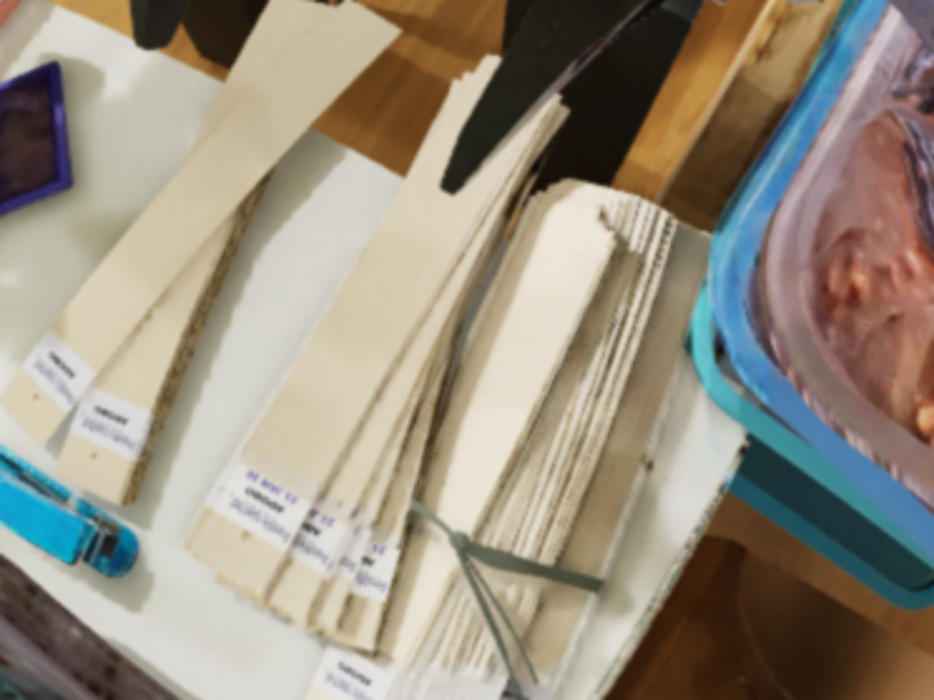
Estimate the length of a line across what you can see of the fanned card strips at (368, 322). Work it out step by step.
Actual span ≈ 4.6 cm
Endpoints: (331, 301), (404, 343)
Span in pixels = √((404 - 331)² + (343 - 301)²) = 84 px
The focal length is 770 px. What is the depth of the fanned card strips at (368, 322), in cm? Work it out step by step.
Depth = focal length · actual span / span in pixels = 770 · 4.6 / 84 = 42.2 cm
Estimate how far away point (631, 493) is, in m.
0.419
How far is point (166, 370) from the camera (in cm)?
42.2
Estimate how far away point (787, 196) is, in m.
0.240
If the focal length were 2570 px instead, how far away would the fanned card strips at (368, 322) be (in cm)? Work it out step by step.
Depth = focal length · actual span / span in pixels = 2570 · 4.6 / 84 = 140.7 cm
